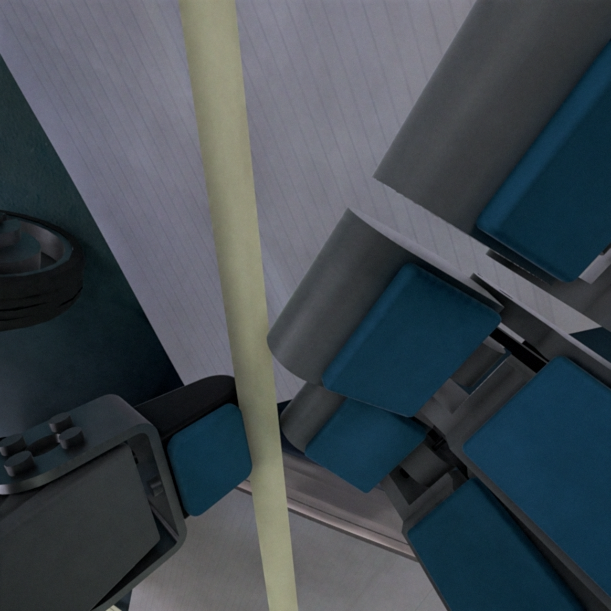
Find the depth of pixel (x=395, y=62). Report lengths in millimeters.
Maybe 173 mm.
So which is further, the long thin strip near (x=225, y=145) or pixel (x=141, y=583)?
Pixel (x=141, y=583) is farther.
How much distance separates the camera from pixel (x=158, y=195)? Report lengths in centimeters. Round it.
The depth is 22 cm.
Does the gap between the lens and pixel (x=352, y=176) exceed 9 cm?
Yes.
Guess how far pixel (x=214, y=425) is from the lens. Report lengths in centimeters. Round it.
8 cm from the camera.
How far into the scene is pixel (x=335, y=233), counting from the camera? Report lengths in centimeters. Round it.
Somewhere near 5 cm.
